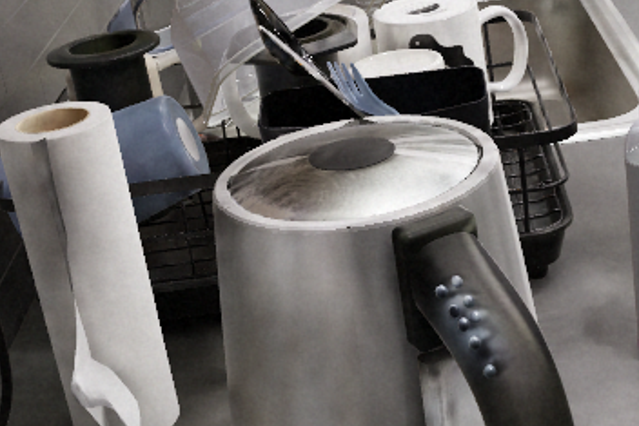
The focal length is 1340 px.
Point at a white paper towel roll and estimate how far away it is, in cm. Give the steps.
Pixel: (46, 182)
Edge pixels: (36, 289), (144, 262)
Size in the image = √((144 − 36)² + (289 − 262)²) = 111 px
True size ≈ 6.4 cm
Depth = focal length × true size ÷ size in the image = 1340 × 6.4 ÷ 111 = 77.3 cm
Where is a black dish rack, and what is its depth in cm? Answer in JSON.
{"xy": [541, 138], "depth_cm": 87.5}
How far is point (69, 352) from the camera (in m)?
0.80
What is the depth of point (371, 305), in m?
0.51
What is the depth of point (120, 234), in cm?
77.9
